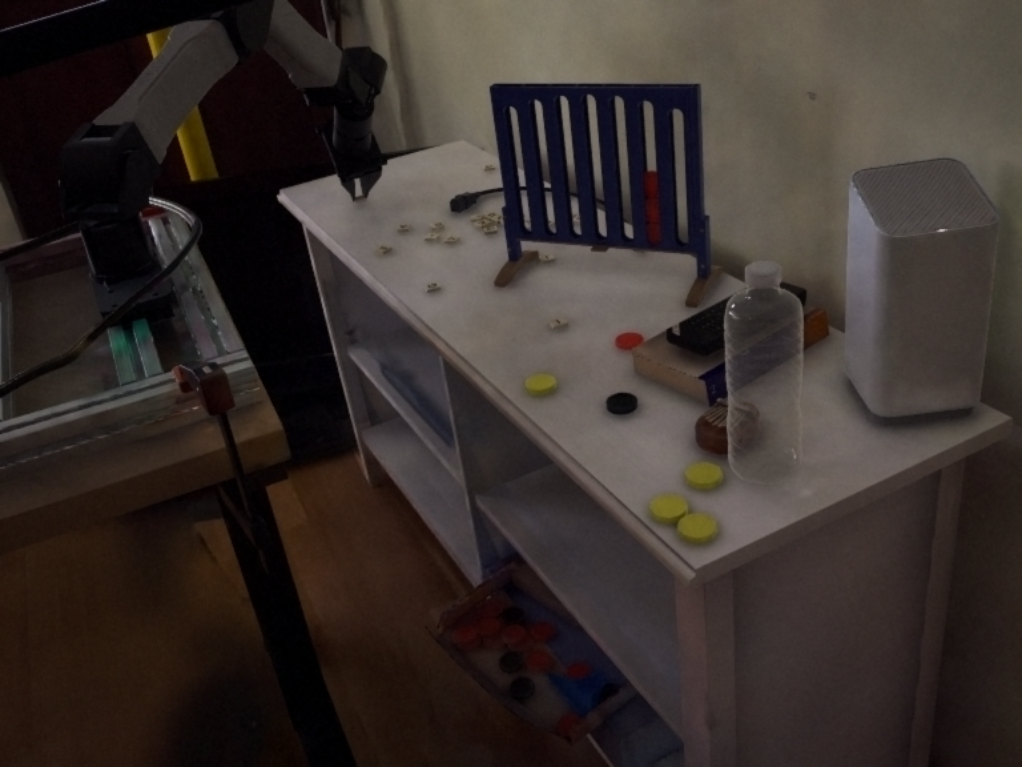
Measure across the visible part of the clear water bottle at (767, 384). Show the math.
Actual size ~ 6.0 cm
Endpoints: (726, 384), (800, 384)
Apparent size = 800 - 726 = 74 px
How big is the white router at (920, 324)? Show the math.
Actual size ~ 23.6 cm
Endpoints: (917, 421), (926, 160)
Apparent size = sqrt((926 - 917)**2 + (421 - 160)**2) = 261 px
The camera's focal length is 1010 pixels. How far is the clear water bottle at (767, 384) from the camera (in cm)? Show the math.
Depth = focal length * actual size / apparent size = 1010 * 6.0 / 74 = 81.9 cm
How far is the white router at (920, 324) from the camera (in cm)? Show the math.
Depth = focal length * actual size / apparent size = 1010 * 23.6 / 261 = 91.3 cm
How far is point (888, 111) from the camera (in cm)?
100.7
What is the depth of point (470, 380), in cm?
114.2
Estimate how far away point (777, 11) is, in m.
1.115
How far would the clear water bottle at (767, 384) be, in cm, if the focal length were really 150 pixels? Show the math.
Depth = focal length * actual size / apparent size = 150 * 6.0 / 74 = 12.2 cm
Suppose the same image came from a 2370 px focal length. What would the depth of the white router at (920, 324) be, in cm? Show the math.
Depth = focal length * actual size / apparent size = 2370 * 23.6 / 261 = 214.3 cm
